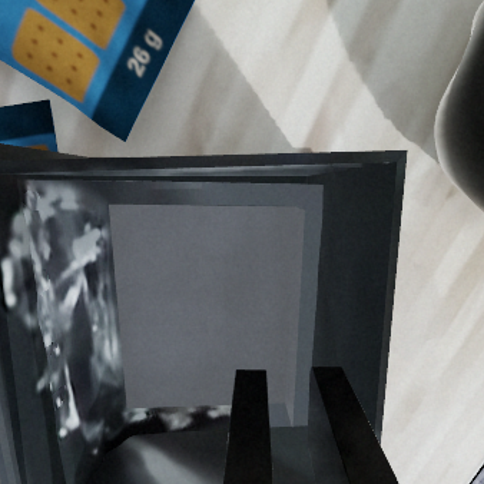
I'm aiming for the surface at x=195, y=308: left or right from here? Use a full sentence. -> The surface at x=195, y=308 lies to the gripper's left.
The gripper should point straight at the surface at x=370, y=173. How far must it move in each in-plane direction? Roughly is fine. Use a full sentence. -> Along its own axes, the gripper should go toward the surface at x=370, y=173 by 1 in right and 2 in up.
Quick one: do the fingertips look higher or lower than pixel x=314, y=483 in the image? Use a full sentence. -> The fingertips are higher in the image.
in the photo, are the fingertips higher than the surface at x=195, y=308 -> No.
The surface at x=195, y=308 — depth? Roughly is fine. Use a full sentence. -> The surface at x=195, y=308 sits 4 in from the camera.
